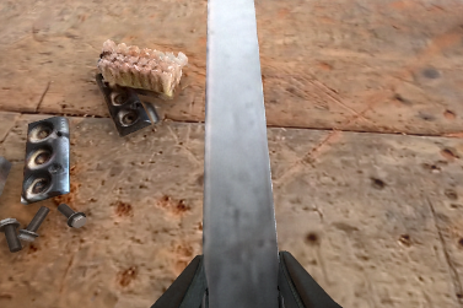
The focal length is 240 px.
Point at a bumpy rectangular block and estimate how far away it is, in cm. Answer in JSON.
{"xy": [120, 68], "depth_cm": 23.1}
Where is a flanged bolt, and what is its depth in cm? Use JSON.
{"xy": [7, 227], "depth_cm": 18.4}
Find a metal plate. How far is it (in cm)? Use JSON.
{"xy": [54, 130], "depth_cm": 22.7}
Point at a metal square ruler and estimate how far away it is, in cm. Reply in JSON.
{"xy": [238, 194], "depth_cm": 10.4}
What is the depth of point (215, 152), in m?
0.113
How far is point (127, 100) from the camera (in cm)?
24.6
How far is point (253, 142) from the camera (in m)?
0.114
